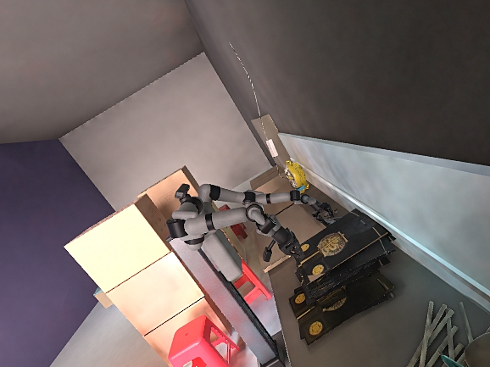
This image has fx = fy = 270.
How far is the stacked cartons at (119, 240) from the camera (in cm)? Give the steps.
Real size ≈ 49.3 cm
Edges: (105, 217), (139, 271)
Size in the image = sqrt((139 - 105)^2 + (271 - 217)^2) = 64 px
Depth = focal length * real size / size in the image = 270 * 49.3 / 64 = 208.0 cm
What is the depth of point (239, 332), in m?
1.544
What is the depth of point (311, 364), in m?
0.907
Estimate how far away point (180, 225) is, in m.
0.973
